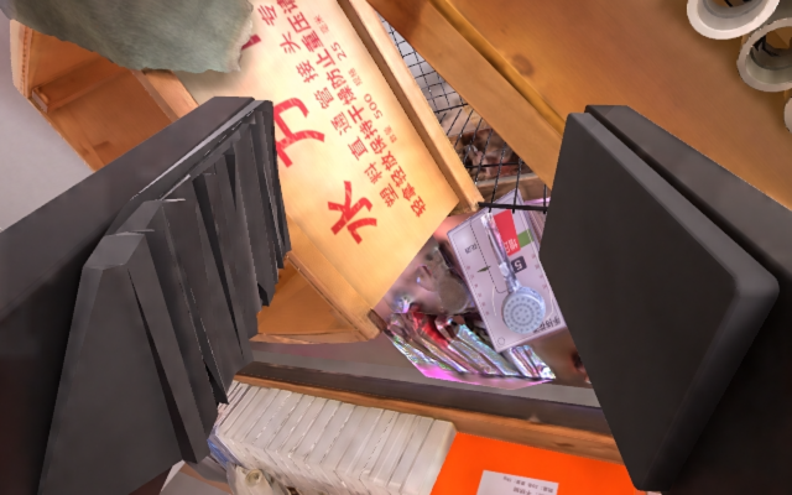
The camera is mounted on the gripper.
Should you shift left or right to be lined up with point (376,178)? left
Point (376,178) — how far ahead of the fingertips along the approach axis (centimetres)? 39.2
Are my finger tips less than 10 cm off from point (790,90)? no
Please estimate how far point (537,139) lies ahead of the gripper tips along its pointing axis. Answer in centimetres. 6.4
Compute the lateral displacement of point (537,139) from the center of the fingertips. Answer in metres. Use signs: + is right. 0.037
